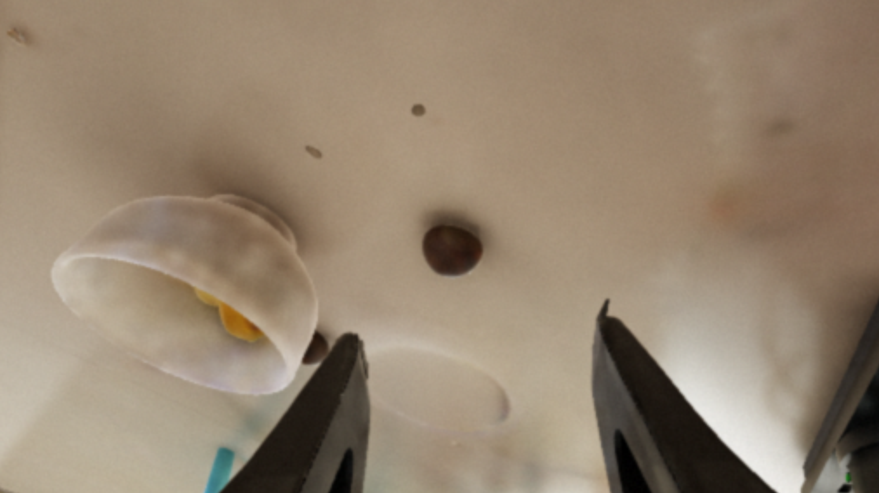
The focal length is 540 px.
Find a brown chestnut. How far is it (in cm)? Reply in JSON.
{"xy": [452, 242], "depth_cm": 24.0}
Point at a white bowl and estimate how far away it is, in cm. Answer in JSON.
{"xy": [136, 247], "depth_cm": 20.9}
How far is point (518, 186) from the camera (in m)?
0.23
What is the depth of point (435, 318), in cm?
31.5
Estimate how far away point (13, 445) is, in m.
0.91
